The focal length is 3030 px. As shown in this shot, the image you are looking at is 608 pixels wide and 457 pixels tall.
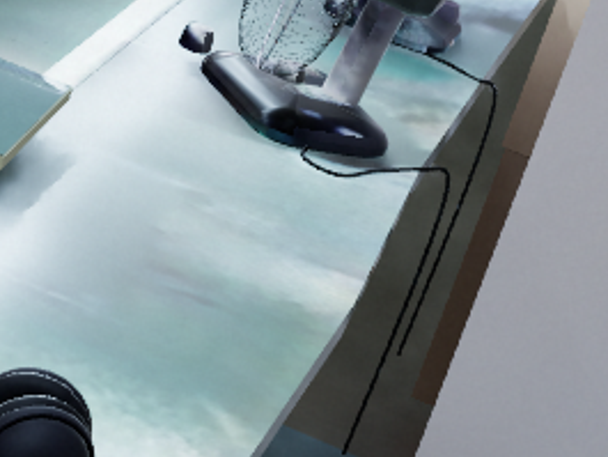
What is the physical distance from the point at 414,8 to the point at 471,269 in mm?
1318

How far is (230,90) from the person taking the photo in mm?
3600

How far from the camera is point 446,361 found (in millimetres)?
4865

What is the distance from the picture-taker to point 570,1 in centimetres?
465.6

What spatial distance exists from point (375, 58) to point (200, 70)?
0.720 ft

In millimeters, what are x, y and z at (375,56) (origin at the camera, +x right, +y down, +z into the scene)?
(85, -205, 3608)

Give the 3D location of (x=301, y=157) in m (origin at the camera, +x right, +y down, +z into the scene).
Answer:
(-0.003, -0.082, 3.513)

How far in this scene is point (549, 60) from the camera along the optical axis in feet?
15.39

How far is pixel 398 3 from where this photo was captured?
3544mm

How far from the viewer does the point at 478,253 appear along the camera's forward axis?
189.06 inches

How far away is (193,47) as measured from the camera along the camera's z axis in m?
3.67

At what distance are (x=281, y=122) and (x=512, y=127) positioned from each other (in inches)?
49.42

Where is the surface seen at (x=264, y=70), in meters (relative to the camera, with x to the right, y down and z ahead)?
(-0.047, -0.191, 3.657)

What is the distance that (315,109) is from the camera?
3584 mm

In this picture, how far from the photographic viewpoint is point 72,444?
2.43m
